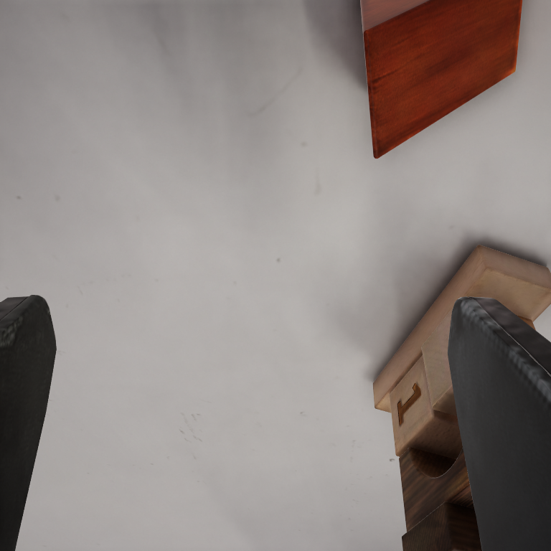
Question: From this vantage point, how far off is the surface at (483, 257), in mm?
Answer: 181mm.

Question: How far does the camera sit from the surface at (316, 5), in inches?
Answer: 5.6in.

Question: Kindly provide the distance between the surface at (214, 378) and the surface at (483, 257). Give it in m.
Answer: 0.140m.

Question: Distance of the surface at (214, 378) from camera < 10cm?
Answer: No.

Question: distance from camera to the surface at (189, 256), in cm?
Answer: 20.4cm.

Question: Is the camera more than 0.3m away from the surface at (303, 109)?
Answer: No.

